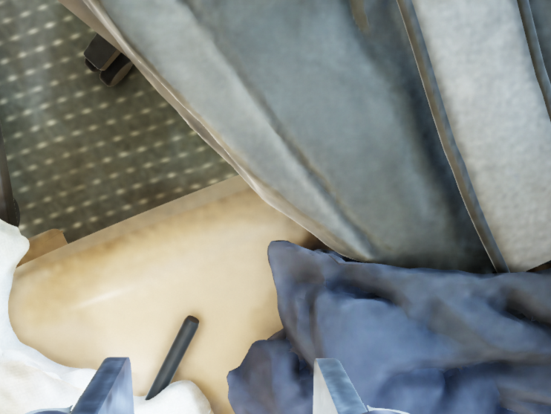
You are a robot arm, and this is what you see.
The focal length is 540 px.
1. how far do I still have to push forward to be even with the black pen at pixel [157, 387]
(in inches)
9
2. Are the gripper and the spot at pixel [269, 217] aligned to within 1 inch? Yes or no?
no
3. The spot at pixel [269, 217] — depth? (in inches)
14
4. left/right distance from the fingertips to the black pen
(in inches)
left by 2
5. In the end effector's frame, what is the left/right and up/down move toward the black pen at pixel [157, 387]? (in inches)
left by 2, down by 4
